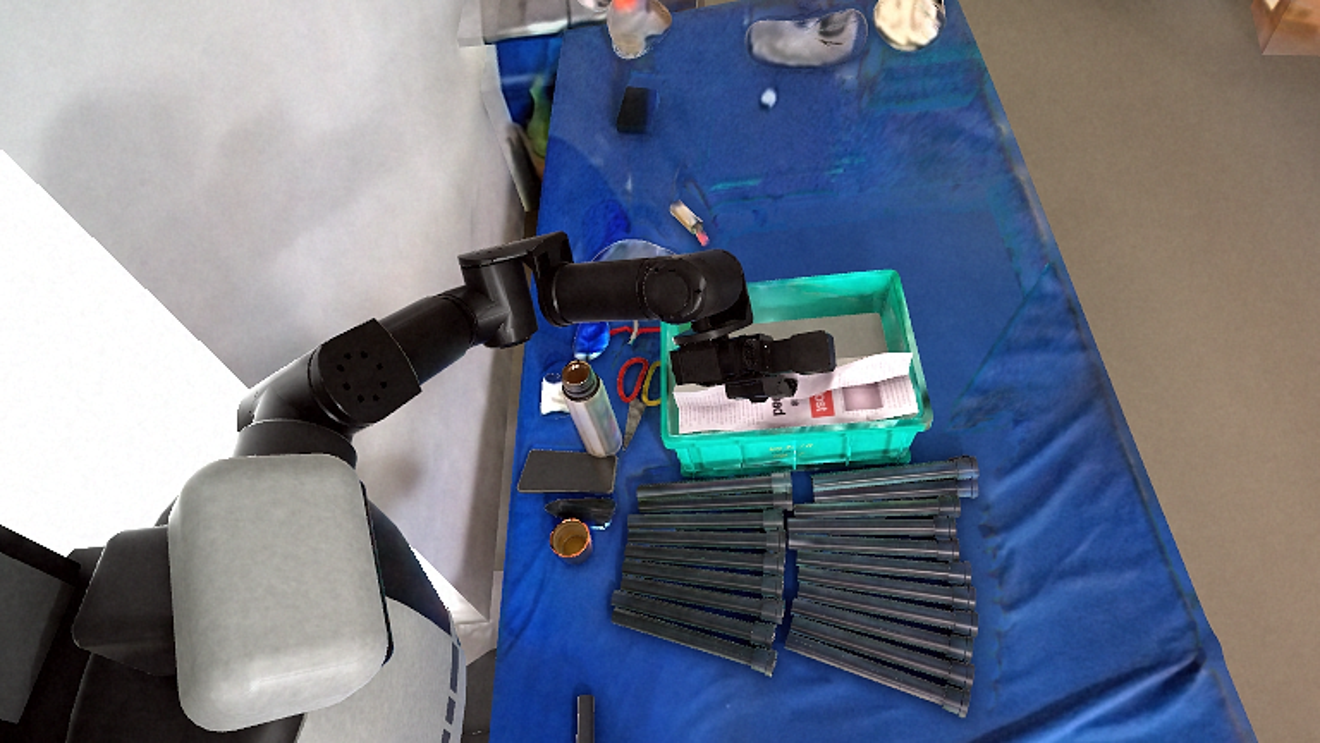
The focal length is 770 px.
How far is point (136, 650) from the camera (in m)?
0.475
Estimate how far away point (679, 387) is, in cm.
115.1
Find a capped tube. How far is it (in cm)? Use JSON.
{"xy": [930, 614], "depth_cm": 108.1}
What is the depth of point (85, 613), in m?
0.472
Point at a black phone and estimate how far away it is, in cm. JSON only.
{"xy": [556, 468], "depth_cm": 132.7}
